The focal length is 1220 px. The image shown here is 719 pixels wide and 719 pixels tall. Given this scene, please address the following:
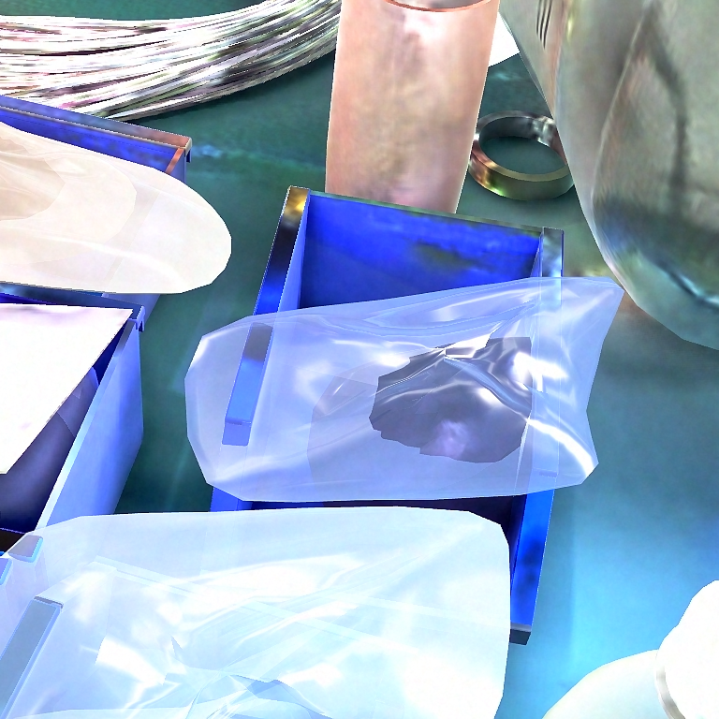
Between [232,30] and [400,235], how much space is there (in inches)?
8.57

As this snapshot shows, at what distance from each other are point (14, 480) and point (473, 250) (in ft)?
0.779

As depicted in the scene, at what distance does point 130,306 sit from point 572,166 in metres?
0.266

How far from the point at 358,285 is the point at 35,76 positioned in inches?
9.14

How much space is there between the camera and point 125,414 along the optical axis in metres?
0.498

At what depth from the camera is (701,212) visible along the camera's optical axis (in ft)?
1.714

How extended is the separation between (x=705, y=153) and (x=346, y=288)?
0.178 metres

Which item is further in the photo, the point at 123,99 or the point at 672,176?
the point at 123,99

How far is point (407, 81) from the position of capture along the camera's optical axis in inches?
20.96

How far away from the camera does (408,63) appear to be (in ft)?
1.725

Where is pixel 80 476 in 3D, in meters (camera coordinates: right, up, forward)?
(-0.102, -0.043, 0.446)

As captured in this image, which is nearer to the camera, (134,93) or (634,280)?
(634,280)

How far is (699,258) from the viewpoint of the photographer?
535 millimetres

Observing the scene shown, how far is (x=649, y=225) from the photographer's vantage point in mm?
549

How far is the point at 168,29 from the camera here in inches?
27.76

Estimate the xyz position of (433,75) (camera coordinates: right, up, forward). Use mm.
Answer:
(32, 124, 530)

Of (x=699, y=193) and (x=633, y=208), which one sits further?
(x=633, y=208)

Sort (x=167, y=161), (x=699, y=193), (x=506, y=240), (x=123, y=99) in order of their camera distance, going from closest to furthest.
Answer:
(x=699, y=193) < (x=506, y=240) < (x=167, y=161) < (x=123, y=99)

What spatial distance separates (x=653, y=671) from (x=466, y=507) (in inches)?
7.76

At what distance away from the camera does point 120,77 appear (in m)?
0.681

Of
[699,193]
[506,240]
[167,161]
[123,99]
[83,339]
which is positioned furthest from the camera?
[123,99]

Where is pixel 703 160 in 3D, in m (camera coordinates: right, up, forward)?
(0.144, 0.083, 0.509)

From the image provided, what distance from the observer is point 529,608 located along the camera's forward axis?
45.0 centimetres
